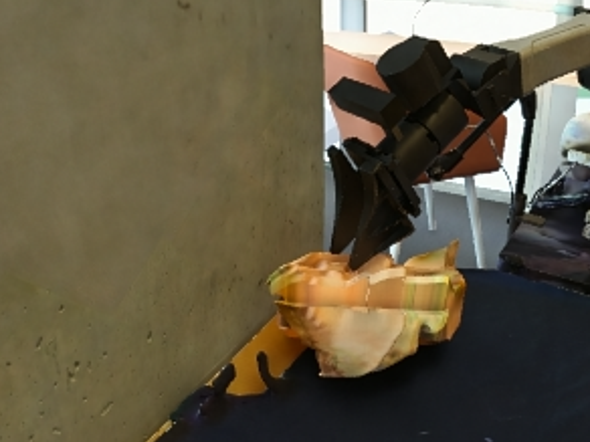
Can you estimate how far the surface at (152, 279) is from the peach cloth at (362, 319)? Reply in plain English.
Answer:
Straight-line distance, the peach cloth at (362, 319) to the surface at (152, 279): 0.205 meters.
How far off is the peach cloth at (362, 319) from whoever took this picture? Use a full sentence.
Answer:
The distance from the camera to the peach cloth at (362, 319) comes out to 0.635 meters.
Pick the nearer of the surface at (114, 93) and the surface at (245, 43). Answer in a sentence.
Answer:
Comparing the surface at (114, 93) with the surface at (245, 43), the nearer to the camera is the surface at (114, 93).
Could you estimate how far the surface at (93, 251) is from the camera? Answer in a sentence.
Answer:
In camera coordinates, the surface at (93, 251) has a depth of 0.499 meters.
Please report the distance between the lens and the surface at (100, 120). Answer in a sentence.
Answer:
Measured from the camera, the surface at (100, 120) is 0.476 meters away.
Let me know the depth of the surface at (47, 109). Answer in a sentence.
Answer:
The surface at (47, 109) lies at roughly 0.426 meters from the camera.
